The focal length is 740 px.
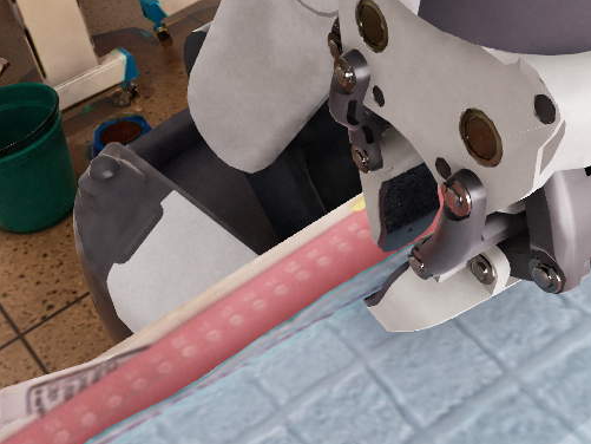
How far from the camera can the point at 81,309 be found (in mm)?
1305

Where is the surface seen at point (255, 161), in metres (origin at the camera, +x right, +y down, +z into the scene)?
(-0.045, -0.067, 0.825)

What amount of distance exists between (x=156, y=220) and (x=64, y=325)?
0.47 meters

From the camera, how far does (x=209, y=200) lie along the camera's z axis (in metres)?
1.12

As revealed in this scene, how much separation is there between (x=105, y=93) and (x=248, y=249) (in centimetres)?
109.7

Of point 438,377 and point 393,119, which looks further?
point 438,377

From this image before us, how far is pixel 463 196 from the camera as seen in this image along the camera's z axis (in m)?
0.16

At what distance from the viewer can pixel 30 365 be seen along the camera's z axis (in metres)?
1.23

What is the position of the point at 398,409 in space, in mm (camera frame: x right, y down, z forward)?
(30, 55, 220)

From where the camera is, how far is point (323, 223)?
0.29 metres

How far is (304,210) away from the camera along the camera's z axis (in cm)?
87.0

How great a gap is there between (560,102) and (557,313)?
4.79 inches

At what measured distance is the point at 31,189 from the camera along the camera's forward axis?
1398 millimetres

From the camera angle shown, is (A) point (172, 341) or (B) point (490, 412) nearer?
(B) point (490, 412)

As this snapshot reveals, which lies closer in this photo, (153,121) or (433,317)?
(433,317)

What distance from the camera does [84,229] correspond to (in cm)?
96.2

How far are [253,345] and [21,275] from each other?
1.25 meters
